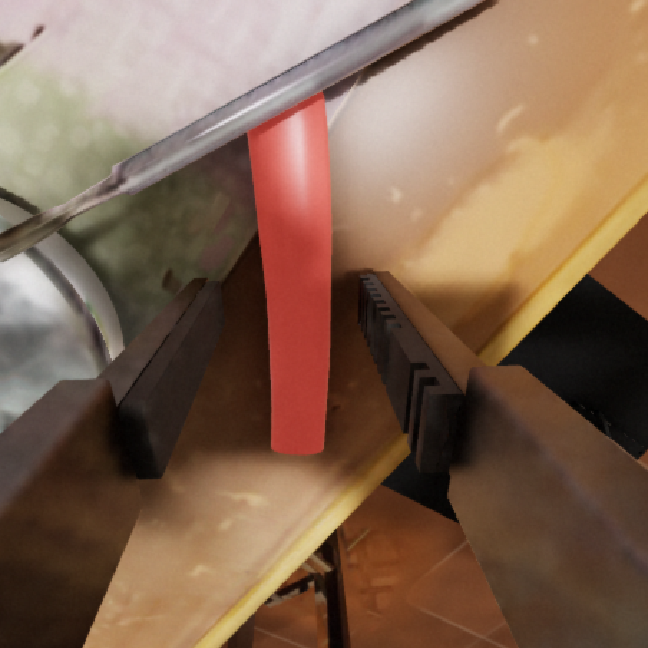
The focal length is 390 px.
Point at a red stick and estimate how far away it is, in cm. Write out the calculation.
Location: (301, 243)
Edges: (263, 276), (330, 271)
Size in the image = √((330 - 263)² + (276 - 271)²) = 67 px
Actual size ≈ 1.6 cm
Distance from the camera = focal length × actual size / size in the image = 390 × 1.6 / 67 = 9.3 cm
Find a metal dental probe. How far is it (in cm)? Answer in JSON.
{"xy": [386, 42], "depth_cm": 6.9}
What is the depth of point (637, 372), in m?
0.656
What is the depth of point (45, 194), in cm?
9.4
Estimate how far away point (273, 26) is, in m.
0.080
